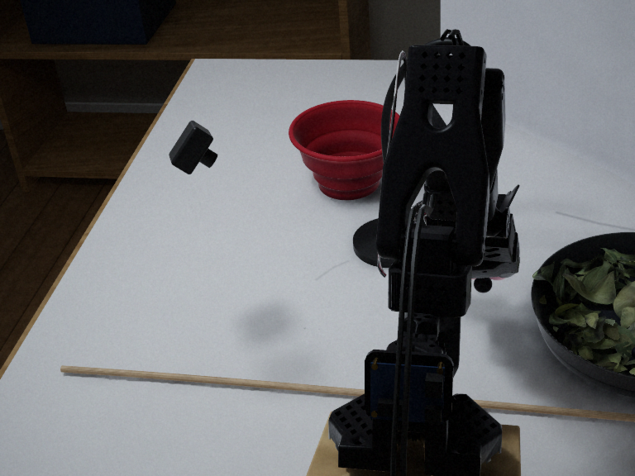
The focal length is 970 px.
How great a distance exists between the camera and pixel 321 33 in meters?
2.311

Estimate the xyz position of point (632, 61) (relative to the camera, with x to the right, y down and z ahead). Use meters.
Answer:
(0.343, -0.193, 1.058)

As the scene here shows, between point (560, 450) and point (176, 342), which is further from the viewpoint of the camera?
point (176, 342)

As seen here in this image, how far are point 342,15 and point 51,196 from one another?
37.82 inches

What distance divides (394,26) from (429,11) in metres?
0.098

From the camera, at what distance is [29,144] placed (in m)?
2.606

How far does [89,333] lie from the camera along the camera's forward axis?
0.981m

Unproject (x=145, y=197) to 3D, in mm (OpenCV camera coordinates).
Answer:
(-210, -50, 1180)

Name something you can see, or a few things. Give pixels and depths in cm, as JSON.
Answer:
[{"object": "red ribbed cup", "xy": [353, 145], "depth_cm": 118.3}, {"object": "wooden stick", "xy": [80, 369], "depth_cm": 92.7}, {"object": "loose leaf", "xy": [560, 289], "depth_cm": 96.3}]

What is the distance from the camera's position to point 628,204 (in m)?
1.091

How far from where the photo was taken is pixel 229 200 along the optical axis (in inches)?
45.66

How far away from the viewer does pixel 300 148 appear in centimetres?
109.0

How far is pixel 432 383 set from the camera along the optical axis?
0.538m

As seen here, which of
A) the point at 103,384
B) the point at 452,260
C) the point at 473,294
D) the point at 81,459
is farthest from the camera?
the point at 473,294

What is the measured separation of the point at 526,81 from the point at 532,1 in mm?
106

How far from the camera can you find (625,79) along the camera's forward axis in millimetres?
1076

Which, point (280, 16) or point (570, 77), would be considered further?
point (280, 16)

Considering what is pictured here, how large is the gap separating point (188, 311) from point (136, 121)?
183.1cm
